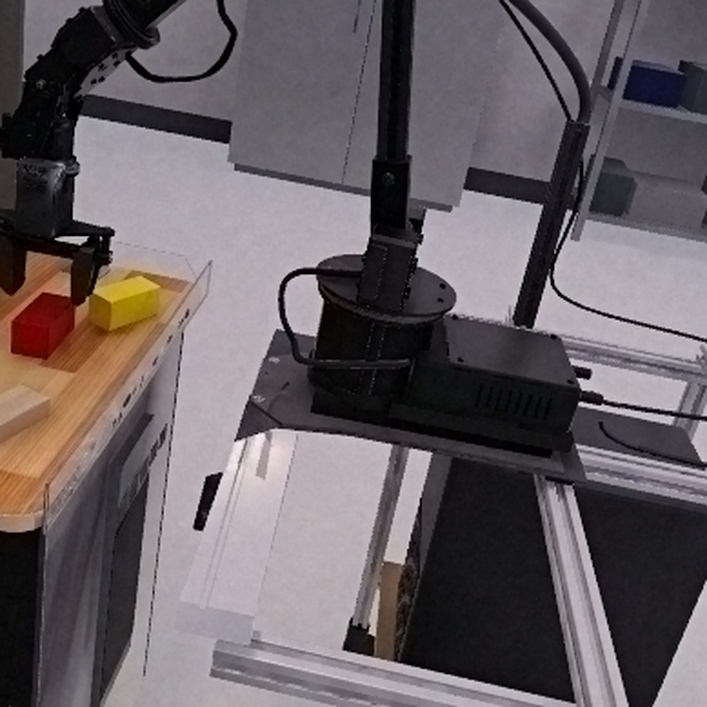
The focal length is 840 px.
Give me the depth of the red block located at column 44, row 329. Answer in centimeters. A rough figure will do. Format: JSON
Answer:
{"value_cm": 64}
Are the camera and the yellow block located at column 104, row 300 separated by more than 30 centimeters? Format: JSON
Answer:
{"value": true}
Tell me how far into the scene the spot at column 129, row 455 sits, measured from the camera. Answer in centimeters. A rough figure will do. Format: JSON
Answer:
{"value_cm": 71}
